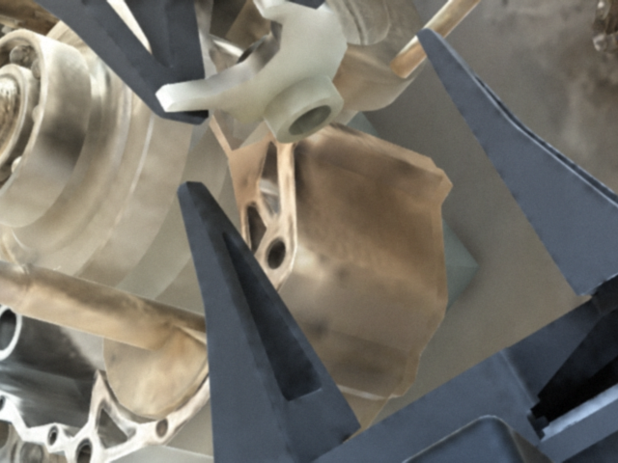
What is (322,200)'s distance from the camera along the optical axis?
1.755ft

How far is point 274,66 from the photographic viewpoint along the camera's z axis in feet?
1.340

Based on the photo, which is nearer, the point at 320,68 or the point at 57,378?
the point at 320,68

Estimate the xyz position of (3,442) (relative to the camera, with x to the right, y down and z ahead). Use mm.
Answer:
(-136, 94, 779)

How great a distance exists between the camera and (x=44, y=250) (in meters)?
0.582

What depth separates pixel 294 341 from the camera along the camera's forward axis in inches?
17.31

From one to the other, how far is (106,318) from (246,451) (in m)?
0.162

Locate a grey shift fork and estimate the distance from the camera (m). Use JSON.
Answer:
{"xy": [303, 66], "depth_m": 0.417}

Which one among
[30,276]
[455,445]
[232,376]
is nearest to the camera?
[455,445]

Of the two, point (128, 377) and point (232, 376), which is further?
point (128, 377)

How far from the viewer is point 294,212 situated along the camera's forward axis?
52.5 cm

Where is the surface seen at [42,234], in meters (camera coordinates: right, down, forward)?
(-0.089, 0.001, 0.584)

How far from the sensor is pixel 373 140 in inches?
21.89

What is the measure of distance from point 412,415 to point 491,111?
0.071 meters

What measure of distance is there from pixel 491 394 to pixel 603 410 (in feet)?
0.079

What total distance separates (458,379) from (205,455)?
0.195 meters

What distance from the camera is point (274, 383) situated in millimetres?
405

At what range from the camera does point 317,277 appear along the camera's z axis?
0.525 meters
